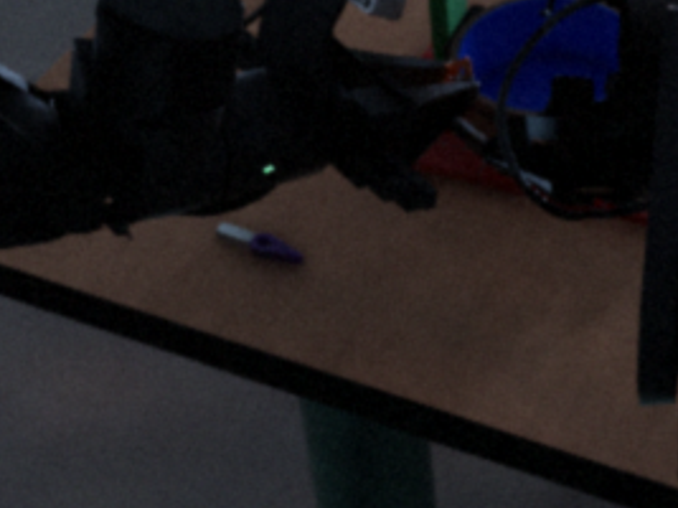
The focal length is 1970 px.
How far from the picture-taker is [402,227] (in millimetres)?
1157

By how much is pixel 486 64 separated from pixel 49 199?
16.33 inches

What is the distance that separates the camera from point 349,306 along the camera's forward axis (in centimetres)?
111.6

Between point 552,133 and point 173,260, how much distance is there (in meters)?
0.339

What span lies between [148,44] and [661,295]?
0.363m

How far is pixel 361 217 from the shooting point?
1.167m

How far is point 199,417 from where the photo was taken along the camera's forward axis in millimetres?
2076

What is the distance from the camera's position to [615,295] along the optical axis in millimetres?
1100

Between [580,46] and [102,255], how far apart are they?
0.323 m

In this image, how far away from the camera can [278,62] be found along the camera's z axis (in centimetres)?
94.7

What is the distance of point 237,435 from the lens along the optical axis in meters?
2.053

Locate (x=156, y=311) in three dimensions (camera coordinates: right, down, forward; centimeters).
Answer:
(-10.3, 3.2, 112.9)

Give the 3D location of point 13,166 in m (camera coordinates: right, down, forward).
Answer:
(-0.142, -0.039, 0.877)

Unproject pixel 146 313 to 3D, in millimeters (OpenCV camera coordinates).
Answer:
(-108, 33, 1129)

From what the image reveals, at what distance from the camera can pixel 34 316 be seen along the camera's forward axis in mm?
2207

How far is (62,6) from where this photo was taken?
2.614 m

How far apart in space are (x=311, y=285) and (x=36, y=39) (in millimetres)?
1514
